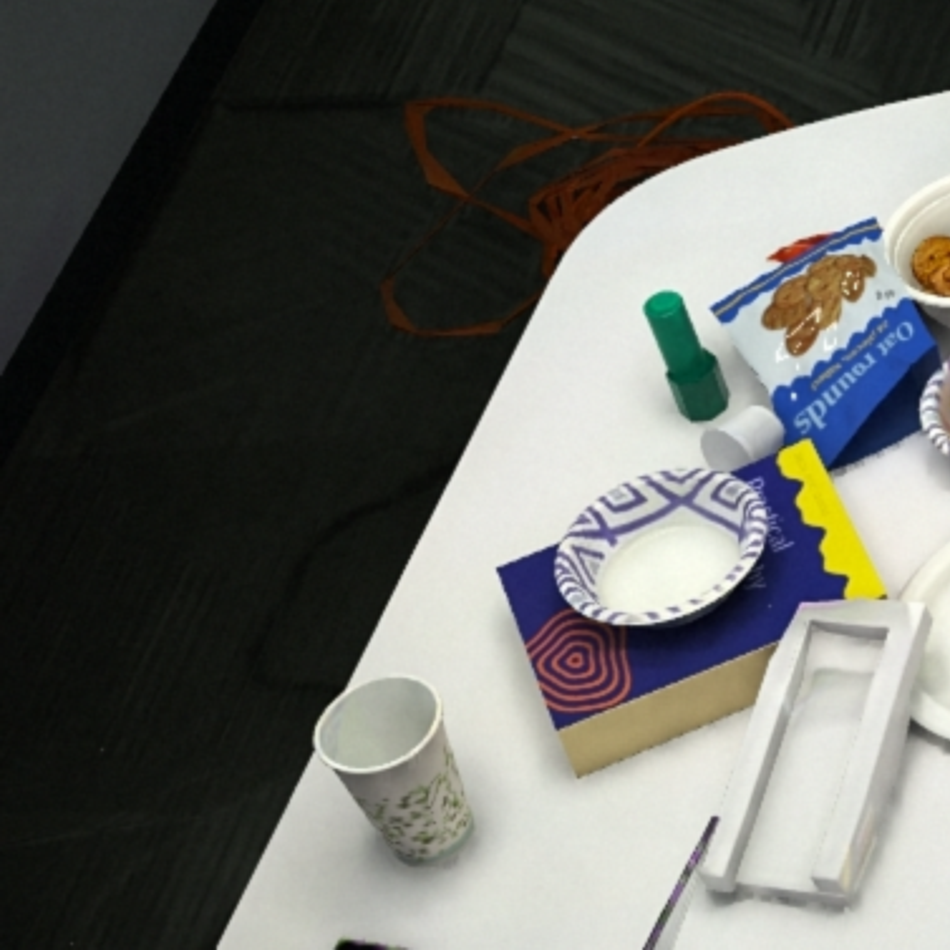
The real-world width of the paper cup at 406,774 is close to 8 cm.
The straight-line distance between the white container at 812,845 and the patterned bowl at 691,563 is 27 cm.
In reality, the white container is 10 cm wide.
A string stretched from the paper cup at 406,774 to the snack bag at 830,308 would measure 52 cm.
